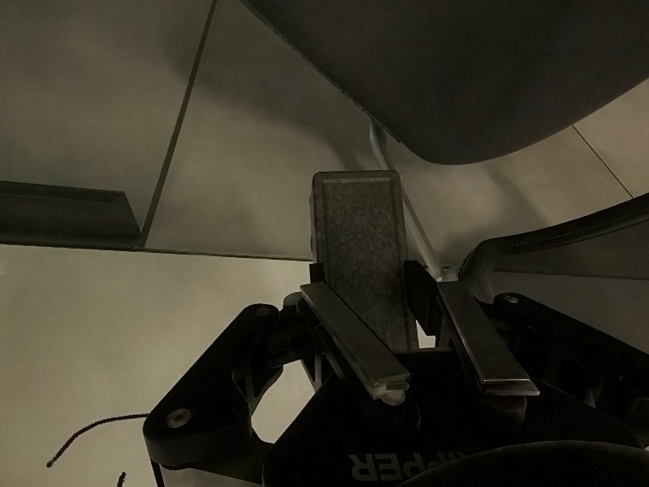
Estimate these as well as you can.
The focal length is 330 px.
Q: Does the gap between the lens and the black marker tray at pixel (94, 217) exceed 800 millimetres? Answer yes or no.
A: No.
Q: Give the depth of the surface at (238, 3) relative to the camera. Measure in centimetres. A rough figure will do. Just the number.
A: 84
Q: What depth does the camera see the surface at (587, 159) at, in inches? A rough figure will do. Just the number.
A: 30
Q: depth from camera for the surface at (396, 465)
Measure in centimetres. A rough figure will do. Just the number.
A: 6
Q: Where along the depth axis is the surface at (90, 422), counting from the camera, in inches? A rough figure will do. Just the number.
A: 11
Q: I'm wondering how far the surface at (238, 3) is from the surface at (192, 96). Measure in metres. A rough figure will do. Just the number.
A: 0.44
